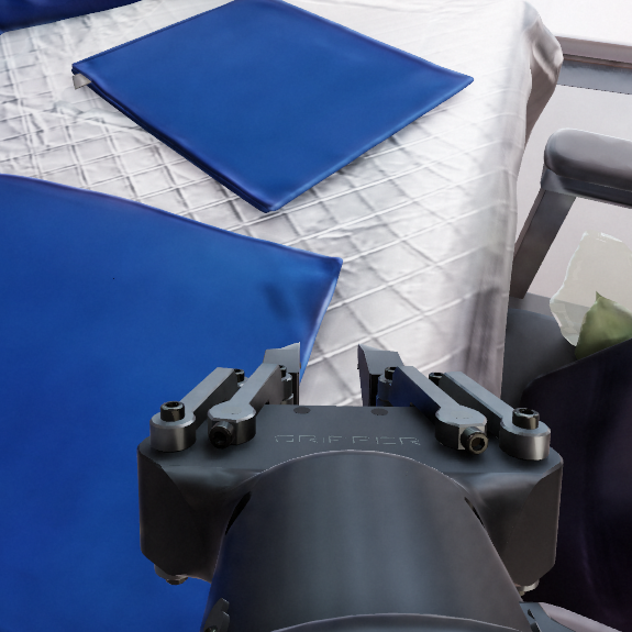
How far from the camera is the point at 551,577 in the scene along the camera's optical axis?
1.600ft

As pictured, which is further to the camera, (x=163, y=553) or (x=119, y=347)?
(x=119, y=347)

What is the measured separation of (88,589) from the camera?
27.7 cm

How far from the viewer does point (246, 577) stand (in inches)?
2.90

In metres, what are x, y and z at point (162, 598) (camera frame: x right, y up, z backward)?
(-0.076, -0.138, -0.276)

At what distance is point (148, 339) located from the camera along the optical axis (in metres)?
0.37

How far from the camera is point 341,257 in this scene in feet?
1.39

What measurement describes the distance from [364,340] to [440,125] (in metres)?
0.28

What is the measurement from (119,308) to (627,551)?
0.42m

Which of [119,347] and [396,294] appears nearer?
[119,347]

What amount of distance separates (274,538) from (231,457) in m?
0.04

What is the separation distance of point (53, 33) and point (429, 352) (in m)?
0.62

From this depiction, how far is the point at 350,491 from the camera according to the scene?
83 mm

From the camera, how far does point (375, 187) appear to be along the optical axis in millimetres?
477

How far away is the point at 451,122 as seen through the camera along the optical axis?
1.773 feet

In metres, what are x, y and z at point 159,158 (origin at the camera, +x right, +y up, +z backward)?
(-0.148, 0.149, -0.494)

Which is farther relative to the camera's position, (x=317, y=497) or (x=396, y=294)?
(x=396, y=294)
